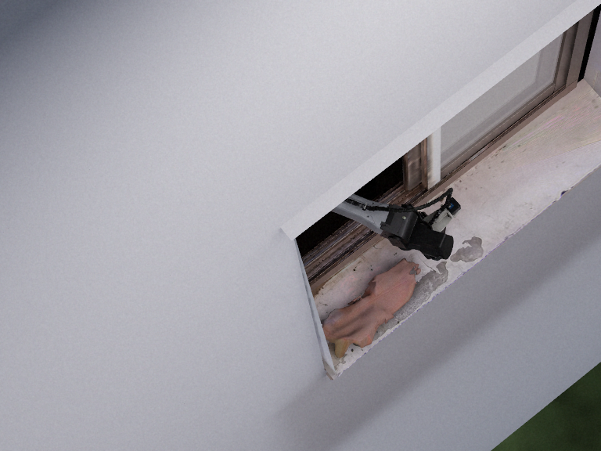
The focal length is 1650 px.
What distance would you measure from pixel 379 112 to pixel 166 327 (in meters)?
0.534

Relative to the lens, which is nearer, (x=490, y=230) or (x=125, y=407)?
(x=125, y=407)

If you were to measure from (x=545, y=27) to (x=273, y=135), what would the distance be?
2.262ft

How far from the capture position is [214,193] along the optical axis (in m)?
2.470

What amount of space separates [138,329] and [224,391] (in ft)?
2.454

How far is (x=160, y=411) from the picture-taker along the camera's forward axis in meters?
3.252

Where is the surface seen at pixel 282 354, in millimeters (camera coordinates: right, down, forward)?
(-39, 276, 3540)

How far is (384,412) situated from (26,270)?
2.843 m

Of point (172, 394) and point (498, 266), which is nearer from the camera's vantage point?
point (172, 394)

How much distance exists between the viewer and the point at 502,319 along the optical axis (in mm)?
5030

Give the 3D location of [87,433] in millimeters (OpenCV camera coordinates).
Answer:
(-392, 382, 3038)

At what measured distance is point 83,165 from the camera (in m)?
2.076

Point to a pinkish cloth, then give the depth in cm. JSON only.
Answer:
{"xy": [391, 290], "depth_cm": 392.9}

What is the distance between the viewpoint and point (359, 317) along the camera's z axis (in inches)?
153.89

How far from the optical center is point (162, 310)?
2.753 metres

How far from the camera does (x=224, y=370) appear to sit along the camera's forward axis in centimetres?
332.9

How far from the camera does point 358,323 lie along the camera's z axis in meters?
3.901

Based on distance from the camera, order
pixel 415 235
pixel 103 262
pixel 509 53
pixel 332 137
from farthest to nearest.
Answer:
1. pixel 415 235
2. pixel 509 53
3. pixel 332 137
4. pixel 103 262
